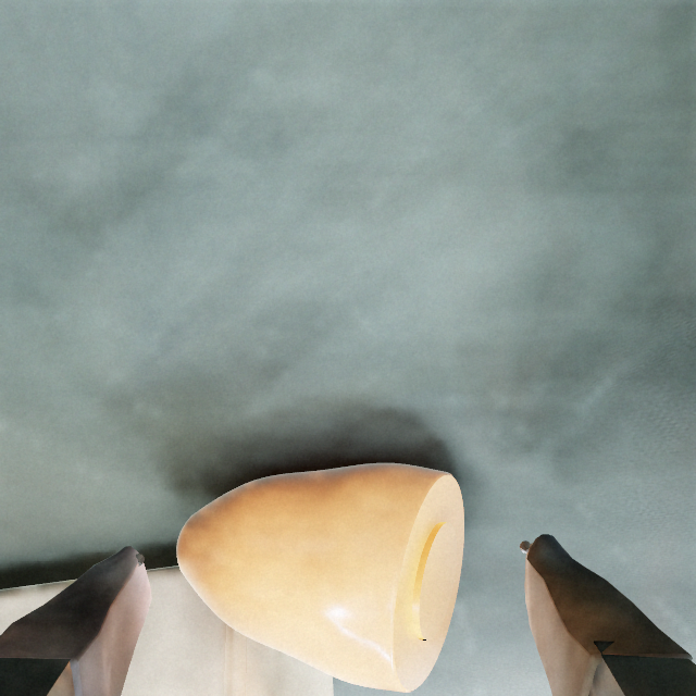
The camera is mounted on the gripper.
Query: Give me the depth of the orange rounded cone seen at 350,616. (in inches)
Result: Close to 4.5 in.
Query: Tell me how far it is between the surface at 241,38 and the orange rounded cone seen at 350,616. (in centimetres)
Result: About 8.0 cm apart.
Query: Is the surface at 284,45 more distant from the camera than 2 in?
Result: Yes.
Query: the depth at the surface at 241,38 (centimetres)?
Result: I'd say 7.6 cm.
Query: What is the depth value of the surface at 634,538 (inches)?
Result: Maybe 6.6 in.
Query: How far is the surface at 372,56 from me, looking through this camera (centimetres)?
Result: About 7.8 cm.
